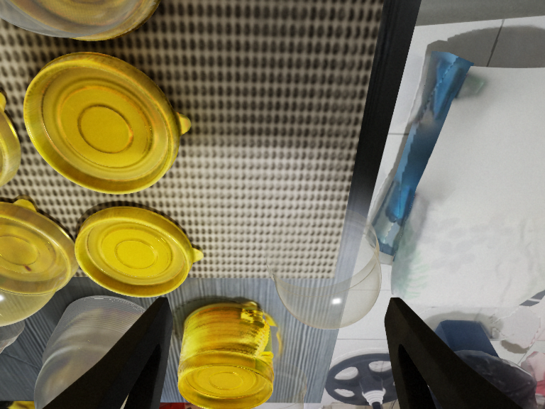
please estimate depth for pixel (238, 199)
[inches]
About 7.9 inches

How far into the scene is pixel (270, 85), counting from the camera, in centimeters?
About 16.4 centimeters

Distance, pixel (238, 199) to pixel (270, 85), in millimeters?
About 66 millimeters

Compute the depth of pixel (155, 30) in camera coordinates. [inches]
About 5.9 inches

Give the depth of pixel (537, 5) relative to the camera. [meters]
About 0.594 meters

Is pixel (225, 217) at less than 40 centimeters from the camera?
Yes

